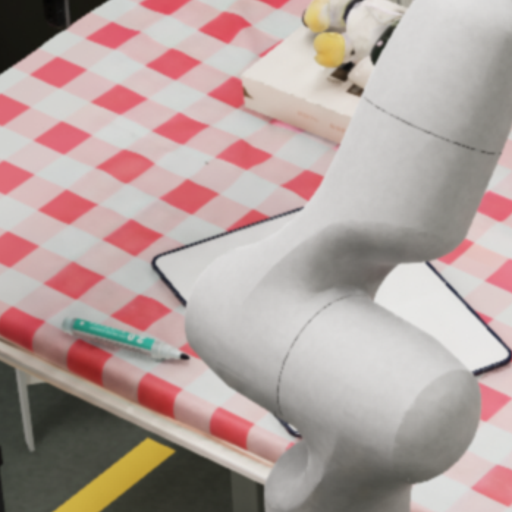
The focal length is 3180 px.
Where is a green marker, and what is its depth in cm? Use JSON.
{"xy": [167, 352], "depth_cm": 288.2}
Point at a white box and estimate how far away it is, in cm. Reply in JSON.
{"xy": [263, 100], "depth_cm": 318.5}
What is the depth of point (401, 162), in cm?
227.2
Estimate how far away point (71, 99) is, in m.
3.20
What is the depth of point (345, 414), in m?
2.28
